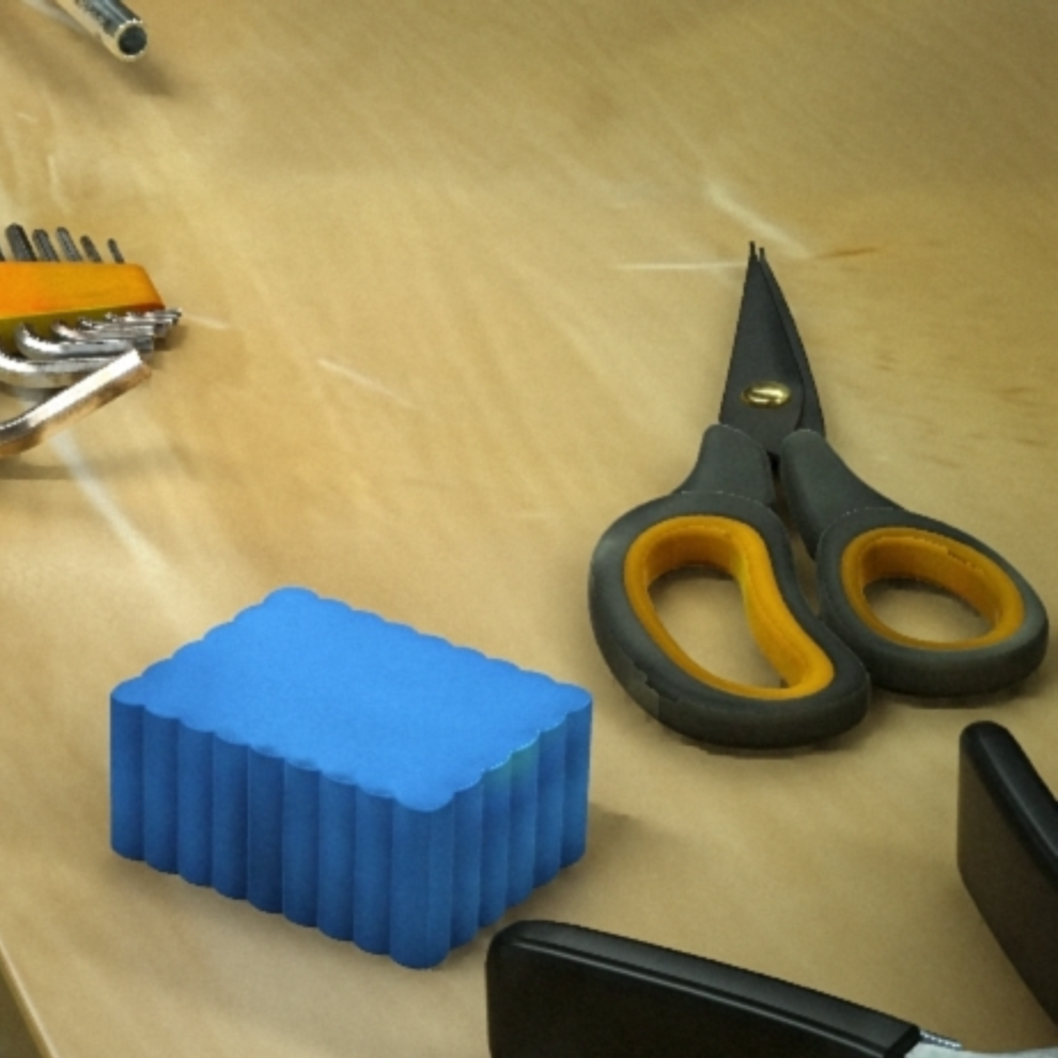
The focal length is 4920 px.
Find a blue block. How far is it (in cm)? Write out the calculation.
Position in the image: (345, 740)
Opposite edges: (112, 691), (580, 858)
Size in pixels = sqrt((580 - 112)^2 + (858 - 691)^2) = 497 px
Physical size ≈ 7.8 cm
Depth = focal length * physical size / size in pixels = 4920 * 7.8 / 497 = 77.2 cm
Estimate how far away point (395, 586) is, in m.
0.860
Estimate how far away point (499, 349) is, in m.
0.942
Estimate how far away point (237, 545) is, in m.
0.875
